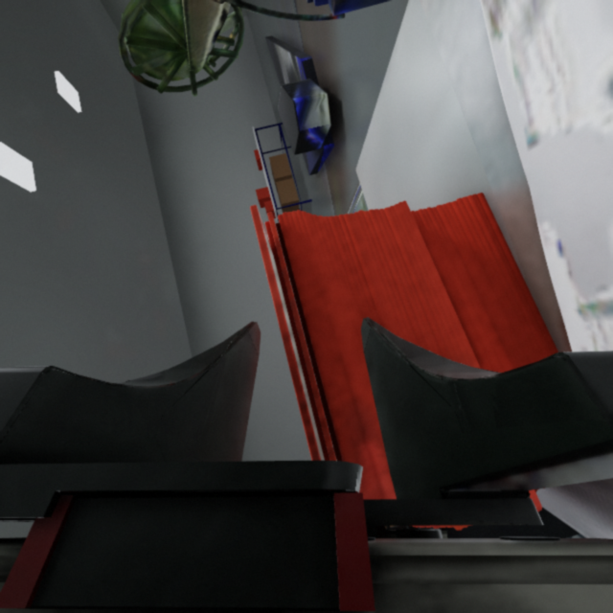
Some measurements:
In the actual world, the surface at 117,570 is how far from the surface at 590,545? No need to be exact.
about 0.04 m
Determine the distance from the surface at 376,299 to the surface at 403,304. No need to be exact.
about 0.02 m
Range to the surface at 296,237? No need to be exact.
about 0.22 m
